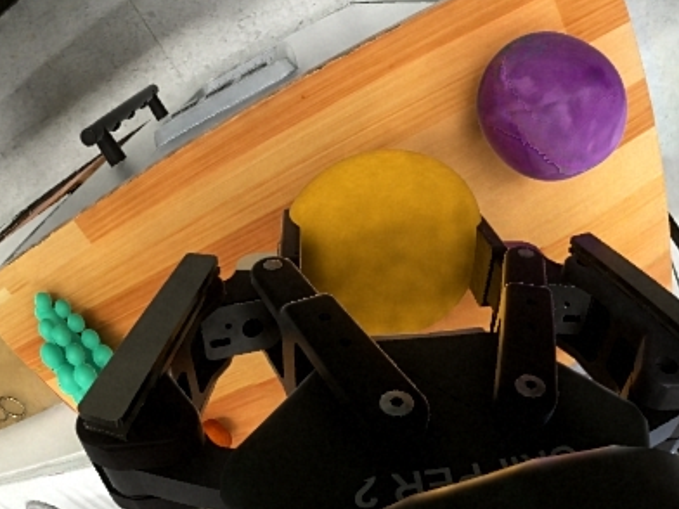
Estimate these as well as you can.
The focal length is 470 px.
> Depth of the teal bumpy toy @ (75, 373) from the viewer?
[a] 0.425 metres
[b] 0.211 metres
[b]
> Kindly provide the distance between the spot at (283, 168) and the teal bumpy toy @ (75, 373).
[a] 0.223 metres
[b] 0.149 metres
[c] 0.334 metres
[b]
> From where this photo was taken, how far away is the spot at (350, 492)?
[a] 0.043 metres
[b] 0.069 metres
[b]
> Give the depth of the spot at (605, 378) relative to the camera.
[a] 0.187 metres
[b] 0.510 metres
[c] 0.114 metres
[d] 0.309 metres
[c]
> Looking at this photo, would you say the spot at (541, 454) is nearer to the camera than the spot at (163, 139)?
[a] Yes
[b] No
[a]
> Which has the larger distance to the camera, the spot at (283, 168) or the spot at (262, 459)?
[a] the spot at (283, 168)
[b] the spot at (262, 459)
[a]
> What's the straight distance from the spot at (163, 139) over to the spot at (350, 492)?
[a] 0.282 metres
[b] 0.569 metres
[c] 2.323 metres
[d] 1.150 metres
[a]
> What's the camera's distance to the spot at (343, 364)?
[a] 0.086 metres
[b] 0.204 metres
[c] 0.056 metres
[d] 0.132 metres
[a]
